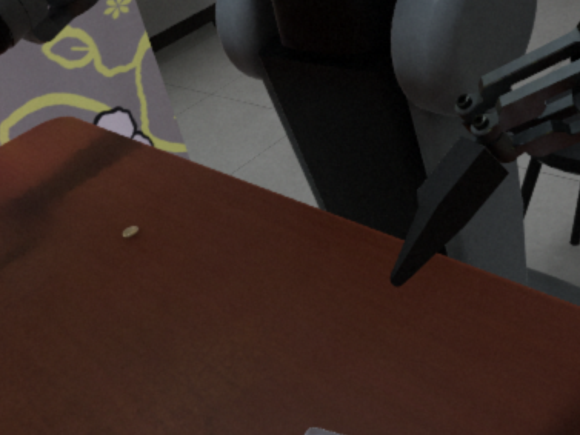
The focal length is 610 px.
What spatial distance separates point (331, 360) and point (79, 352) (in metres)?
0.19

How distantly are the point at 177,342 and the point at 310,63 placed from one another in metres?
0.28

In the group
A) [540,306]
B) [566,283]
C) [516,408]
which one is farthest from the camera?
[566,283]

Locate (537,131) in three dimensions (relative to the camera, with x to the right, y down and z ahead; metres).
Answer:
(0.090, -0.031, 0.236)

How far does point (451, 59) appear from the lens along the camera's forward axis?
46.6cm

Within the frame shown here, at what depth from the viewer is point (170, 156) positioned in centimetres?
67.5

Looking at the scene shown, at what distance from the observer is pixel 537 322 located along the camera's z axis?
39.3 centimetres

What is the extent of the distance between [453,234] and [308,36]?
0.35 m

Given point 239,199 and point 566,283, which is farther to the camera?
point 566,283

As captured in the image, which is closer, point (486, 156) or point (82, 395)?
point (486, 156)

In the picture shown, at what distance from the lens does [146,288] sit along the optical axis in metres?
0.49

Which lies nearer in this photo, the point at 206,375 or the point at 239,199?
the point at 206,375

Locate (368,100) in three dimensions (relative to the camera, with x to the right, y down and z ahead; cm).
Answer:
(6.7, -10.1, 54.4)

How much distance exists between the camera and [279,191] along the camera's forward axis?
6.391ft

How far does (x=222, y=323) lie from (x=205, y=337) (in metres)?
0.02

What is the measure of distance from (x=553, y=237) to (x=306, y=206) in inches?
46.15

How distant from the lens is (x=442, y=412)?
1.154 ft

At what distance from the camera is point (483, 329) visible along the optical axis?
39.5 centimetres

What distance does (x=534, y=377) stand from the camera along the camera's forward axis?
36.1cm

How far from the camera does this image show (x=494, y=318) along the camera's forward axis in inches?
15.78

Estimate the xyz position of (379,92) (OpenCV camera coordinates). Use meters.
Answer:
(0.073, -0.104, 0.527)

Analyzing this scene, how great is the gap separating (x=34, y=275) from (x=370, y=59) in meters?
0.35

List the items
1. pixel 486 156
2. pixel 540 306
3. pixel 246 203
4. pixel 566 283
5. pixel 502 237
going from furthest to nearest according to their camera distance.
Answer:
pixel 566 283 → pixel 502 237 → pixel 246 203 → pixel 540 306 → pixel 486 156
